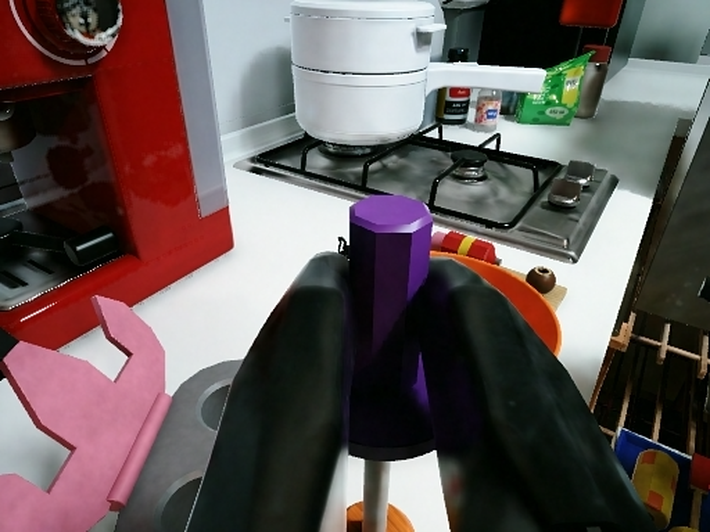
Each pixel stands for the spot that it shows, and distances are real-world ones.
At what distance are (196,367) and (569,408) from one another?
13.16 inches

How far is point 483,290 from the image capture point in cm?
7.5

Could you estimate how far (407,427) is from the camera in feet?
0.32

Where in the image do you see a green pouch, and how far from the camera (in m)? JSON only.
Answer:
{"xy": [562, 96], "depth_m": 0.904}

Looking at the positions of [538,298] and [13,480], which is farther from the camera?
[538,298]

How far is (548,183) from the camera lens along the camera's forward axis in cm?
65.0

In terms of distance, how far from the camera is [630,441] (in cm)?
40.3

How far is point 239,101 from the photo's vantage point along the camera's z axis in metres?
0.74

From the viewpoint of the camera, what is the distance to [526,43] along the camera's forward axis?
3.620 ft

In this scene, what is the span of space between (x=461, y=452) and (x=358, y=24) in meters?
0.60

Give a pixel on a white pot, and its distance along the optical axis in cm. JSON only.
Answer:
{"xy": [339, 86], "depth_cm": 61.8}

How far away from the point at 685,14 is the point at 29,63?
1711 millimetres

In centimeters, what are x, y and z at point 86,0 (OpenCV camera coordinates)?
(-15.9, -15.7, 28.5)

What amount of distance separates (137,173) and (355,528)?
326 mm

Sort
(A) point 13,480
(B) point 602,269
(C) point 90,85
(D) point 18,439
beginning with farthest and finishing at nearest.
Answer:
(B) point 602,269 > (C) point 90,85 > (D) point 18,439 > (A) point 13,480

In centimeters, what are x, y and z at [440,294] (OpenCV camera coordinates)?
(1.4, 0.5, 8.1)

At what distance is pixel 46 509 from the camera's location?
6.15 inches

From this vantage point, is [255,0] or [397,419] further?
[255,0]

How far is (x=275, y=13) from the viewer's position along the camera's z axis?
29.61 inches
